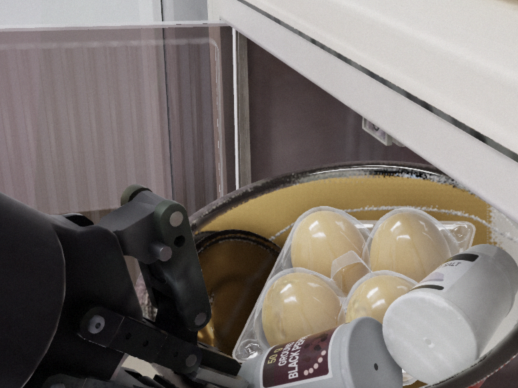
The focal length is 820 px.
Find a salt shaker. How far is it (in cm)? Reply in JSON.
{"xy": [436, 317], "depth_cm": 33.7}
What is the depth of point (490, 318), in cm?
34.8
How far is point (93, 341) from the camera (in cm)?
27.8
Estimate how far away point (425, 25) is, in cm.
26.6
